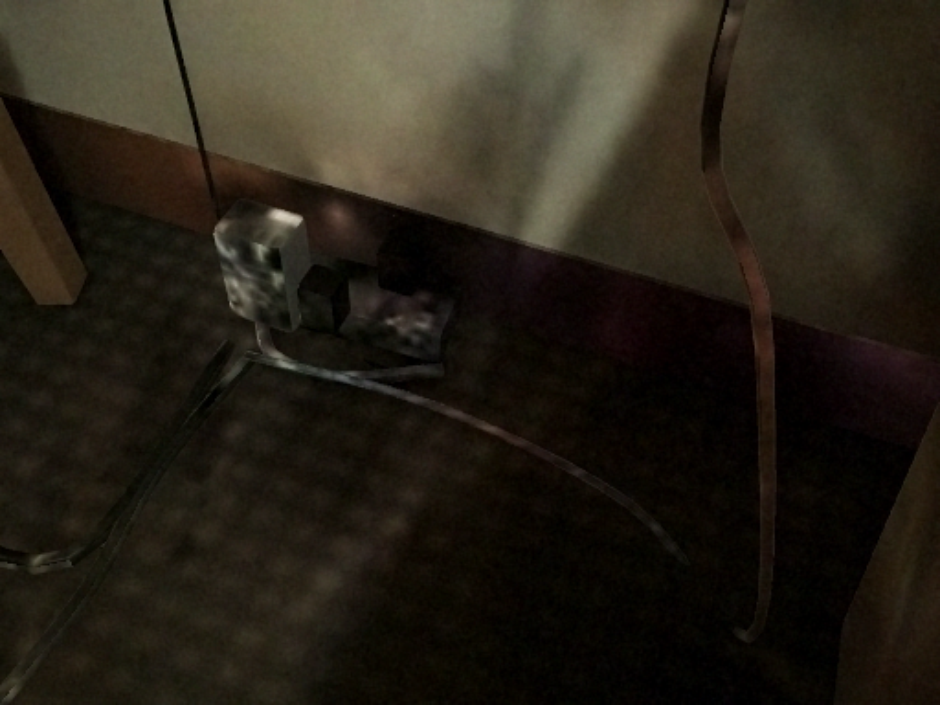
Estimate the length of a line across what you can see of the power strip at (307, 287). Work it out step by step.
True span ≈ 17.0 cm
Edges: (222, 271), (458, 318)
Span in pixels = √((458 - 222)² + (318 - 271)²) = 241 px
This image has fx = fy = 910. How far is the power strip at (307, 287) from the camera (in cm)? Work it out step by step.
Distance = focal length · true span / span in pixels = 910 · 17.0 / 241 = 64.2 cm
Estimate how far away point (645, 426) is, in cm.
63.1
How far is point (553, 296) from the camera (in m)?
0.65
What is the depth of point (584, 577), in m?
0.56
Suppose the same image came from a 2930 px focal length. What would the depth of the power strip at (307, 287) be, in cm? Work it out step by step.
Distance = focal length · true span / span in pixels = 2930 · 17.0 / 241 = 206.7 cm
